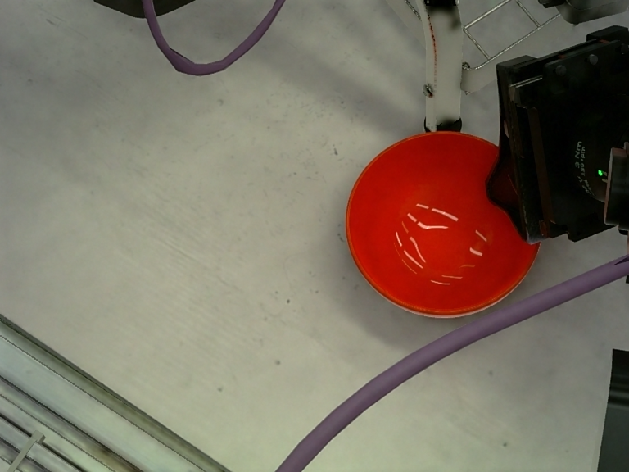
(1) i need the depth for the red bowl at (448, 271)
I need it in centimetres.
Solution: 99.2
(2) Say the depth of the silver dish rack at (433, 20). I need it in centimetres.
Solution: 90.1
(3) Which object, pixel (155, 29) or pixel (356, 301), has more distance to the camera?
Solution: pixel (356, 301)
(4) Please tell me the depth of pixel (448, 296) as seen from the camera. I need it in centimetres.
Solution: 98.0
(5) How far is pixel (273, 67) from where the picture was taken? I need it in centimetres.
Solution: 106.2
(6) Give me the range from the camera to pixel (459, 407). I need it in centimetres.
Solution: 97.4
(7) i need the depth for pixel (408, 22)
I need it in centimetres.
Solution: 100.2
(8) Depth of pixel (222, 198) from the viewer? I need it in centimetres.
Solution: 103.1
